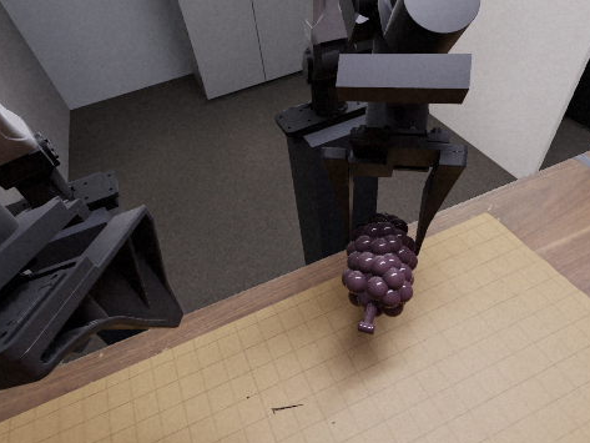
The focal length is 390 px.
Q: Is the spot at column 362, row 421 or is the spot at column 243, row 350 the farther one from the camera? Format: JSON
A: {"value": "spot at column 243, row 350"}
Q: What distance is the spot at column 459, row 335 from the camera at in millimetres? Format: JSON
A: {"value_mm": 424}
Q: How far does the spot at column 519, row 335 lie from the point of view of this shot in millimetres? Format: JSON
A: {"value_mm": 417}
